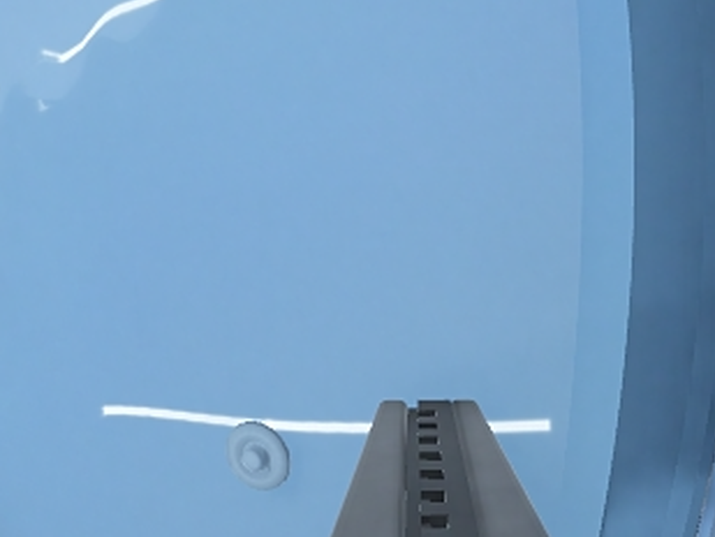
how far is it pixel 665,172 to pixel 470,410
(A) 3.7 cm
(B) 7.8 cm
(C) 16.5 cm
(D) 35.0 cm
A

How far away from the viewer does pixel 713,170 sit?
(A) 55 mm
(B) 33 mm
A

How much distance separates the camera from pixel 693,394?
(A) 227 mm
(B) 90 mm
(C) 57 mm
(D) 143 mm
C

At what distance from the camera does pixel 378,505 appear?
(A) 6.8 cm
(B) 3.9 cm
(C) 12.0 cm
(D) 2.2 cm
B

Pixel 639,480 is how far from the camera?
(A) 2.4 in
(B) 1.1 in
A

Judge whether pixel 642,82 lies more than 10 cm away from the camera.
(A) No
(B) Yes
A

